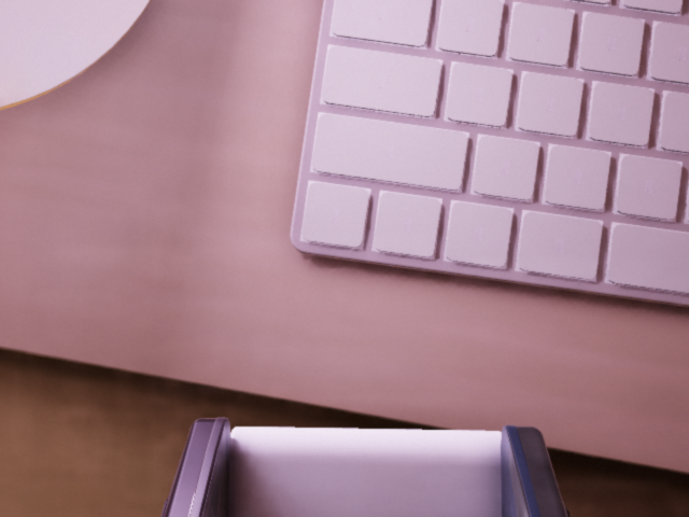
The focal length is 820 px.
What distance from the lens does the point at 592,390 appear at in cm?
21.3

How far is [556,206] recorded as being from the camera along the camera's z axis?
8.44 inches

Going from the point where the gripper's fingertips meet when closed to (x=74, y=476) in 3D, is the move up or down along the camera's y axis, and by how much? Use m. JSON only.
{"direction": "down", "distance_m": 0.022}

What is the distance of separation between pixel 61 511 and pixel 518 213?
0.492 feet

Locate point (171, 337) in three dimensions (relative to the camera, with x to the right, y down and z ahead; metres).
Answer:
(-0.045, 0.021, 0.215)

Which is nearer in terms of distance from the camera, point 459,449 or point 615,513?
point 459,449

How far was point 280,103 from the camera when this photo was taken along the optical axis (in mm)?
223

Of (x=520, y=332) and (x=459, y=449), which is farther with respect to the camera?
(x=520, y=332)

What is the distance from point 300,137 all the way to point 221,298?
0.05 meters

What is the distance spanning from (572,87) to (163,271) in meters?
0.12

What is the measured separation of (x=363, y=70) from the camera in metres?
0.22

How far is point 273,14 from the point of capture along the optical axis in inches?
8.89

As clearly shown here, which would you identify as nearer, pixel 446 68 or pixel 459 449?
pixel 459 449

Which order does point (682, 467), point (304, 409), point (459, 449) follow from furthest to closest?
point (304, 409) → point (682, 467) → point (459, 449)

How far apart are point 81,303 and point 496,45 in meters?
0.13

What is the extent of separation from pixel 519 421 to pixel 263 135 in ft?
0.34

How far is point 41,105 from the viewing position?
0.22 meters

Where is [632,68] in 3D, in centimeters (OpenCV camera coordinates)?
(7.6, -5.0, 21.5)

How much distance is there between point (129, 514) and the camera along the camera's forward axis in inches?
9.00

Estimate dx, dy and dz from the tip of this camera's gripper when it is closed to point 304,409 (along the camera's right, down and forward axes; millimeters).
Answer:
(-16, 4, 77)

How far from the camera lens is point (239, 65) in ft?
0.73

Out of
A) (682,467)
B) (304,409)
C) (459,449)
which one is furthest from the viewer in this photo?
(304,409)

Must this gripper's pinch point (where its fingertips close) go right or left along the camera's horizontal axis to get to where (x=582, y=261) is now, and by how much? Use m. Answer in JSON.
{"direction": "right", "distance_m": 0.058}

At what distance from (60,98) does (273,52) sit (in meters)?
0.06

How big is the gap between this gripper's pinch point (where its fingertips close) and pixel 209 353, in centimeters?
7.3

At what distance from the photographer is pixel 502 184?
21.4 cm

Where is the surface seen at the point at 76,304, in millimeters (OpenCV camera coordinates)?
(-71, 12, 216)
